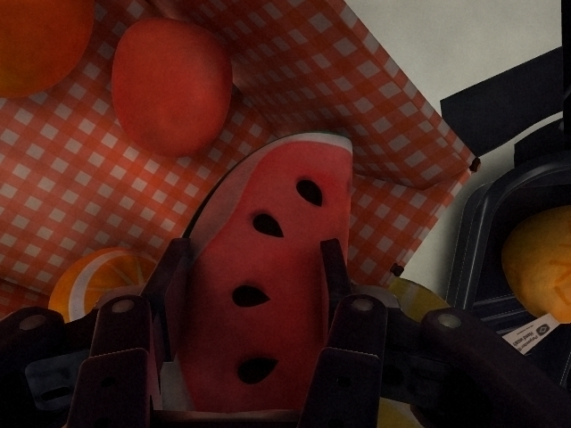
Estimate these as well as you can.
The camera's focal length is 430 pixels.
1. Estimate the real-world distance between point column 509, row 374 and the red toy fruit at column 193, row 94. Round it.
12 cm.
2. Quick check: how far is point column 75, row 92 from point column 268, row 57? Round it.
9 cm.
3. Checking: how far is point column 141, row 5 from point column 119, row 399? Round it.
17 cm.
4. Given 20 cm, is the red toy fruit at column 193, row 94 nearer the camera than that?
Yes.
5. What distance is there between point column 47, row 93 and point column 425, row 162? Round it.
15 cm.
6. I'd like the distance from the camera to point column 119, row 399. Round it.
7 cm.
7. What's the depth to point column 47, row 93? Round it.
18 cm.
